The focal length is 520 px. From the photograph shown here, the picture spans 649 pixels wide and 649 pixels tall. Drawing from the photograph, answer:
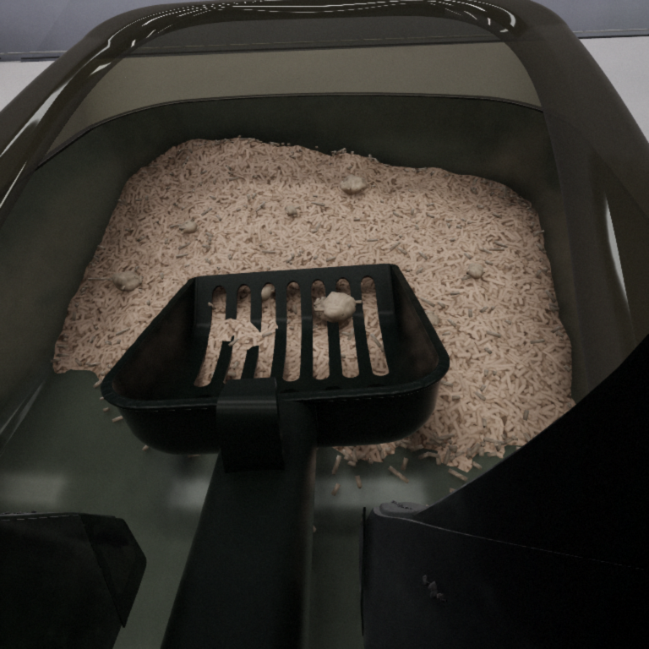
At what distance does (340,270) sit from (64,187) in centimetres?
14.3

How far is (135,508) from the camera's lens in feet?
0.586

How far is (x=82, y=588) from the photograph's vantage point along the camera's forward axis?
80 mm

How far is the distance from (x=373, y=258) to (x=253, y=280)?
6.2 cm

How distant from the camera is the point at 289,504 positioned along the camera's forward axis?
10.2 cm

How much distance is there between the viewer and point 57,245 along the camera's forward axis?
0.247 metres

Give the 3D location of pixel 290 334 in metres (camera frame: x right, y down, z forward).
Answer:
(-0.015, 0.004, 0.227)

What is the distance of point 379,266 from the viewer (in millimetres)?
237

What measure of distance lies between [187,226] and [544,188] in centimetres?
18.5

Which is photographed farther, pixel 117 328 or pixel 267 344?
pixel 117 328

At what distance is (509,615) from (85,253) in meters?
0.279

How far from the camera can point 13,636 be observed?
6.2 cm

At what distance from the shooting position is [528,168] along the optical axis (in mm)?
276

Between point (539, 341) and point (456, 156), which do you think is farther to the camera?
point (456, 156)

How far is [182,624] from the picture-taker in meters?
0.079

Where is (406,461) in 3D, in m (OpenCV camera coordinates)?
(0.029, 0.049, 0.185)

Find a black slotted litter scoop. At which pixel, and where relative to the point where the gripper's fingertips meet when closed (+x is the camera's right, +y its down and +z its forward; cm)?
(279, 425), offset (0.5, -1.4, 1.2)
